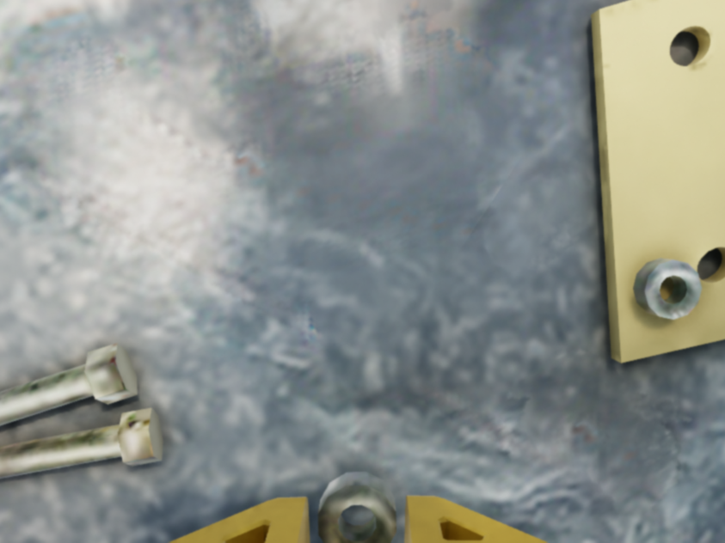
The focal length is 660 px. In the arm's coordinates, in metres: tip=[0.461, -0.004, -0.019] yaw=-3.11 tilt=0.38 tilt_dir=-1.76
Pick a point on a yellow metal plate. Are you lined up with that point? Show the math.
Yellow metal plate: pixel (689, 143)
Going straight down, the gripper lands at: (345, 438)
Offset right in the picture ≈ 0.062 m
Offset up in the picture ≈ 0.055 m
Picture right, in the arm's axes = (cos(yaw), sin(yaw)) = (cos(-3.11), sin(-3.11)) = (-1.000, -0.032)
Picture up, in the arm's axes = (-sin(yaw), cos(yaw)) = (0.032, -1.000)
Move = offset right × picture right + offset up × picture up = 0.062 × (-1.000, -0.032) + 0.055 × (0.032, -1.000) = (-0.060, -0.057) m
Goal = tip + move = (0.461, -0.004) + (-0.060, -0.057) = (0.401, -0.061) m
Length of the move = √((-0.060)² + (-0.057)²) = 0.083 m
Lined up (within 0.02 m)? 0.083 ≥ 0.02, so no
